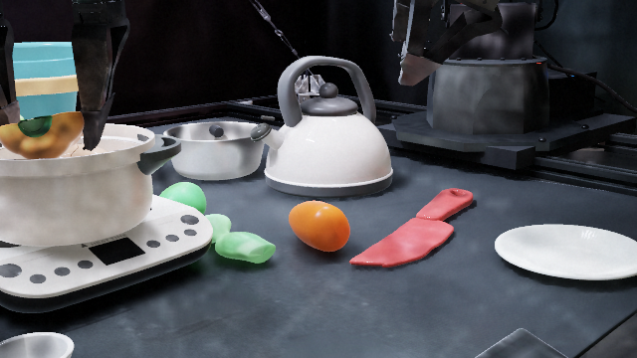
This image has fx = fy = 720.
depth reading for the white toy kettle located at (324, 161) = 25 inches
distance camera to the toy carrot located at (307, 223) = 20 inches
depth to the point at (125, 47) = 38 inches
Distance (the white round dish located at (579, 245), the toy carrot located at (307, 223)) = 8 inches
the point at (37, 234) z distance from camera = 16 inches
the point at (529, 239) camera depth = 20 inches
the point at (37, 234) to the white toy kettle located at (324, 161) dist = 11 inches
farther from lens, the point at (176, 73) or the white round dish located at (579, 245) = the point at (176, 73)
